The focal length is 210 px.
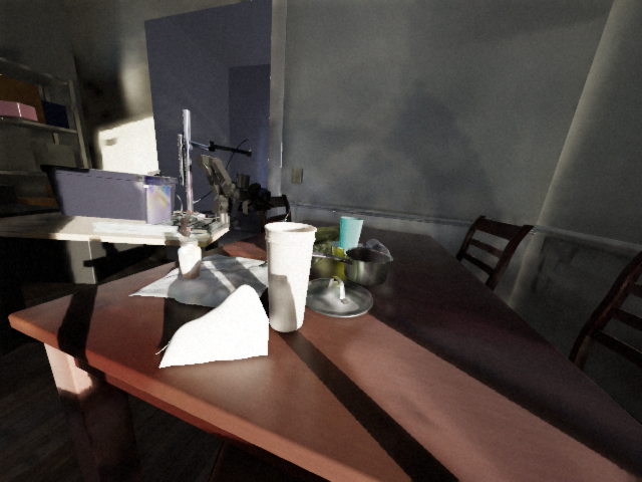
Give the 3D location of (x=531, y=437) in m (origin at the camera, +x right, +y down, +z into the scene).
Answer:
(0.255, 0.238, 0.251)

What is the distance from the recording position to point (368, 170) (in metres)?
1.569

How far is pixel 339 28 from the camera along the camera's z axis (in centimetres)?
143.7

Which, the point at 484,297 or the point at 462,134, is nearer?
the point at 484,297

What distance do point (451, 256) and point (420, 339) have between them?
768 mm

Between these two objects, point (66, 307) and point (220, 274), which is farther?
point (220, 274)

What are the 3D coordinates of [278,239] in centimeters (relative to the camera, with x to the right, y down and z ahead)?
(-7.0, -0.2, 33.7)

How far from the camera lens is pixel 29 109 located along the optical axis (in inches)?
15.42

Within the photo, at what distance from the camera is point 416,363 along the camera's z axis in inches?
13.69

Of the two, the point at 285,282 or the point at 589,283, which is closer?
the point at 285,282

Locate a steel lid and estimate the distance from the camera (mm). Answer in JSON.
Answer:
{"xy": [335, 303], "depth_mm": 490}

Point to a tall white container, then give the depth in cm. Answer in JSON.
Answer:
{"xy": [289, 273], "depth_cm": 35.4}

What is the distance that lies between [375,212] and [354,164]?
0.405m

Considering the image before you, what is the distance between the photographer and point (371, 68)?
1429 millimetres

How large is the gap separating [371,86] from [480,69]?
0.650m

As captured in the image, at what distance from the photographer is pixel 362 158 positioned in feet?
5.132

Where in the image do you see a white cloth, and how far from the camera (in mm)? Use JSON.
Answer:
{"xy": [242, 339], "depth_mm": 323}

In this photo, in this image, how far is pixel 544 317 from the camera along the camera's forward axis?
3.795 feet

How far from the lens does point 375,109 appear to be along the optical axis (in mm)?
1472

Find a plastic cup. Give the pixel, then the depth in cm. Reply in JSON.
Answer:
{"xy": [353, 228], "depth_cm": 75.8}

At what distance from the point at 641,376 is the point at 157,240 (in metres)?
1.832

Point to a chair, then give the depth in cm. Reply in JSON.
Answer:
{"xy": [607, 309], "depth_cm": 73.0}
